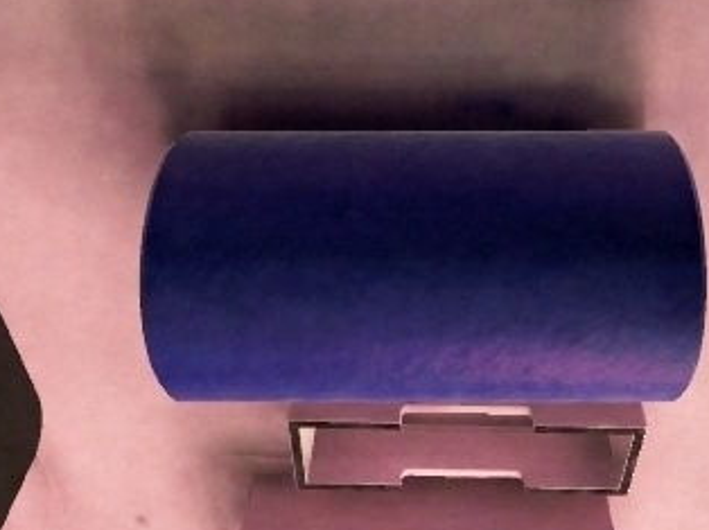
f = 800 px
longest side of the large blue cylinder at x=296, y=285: 6 centimetres
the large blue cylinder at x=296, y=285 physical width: 3 centimetres
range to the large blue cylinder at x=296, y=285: 8 centimetres
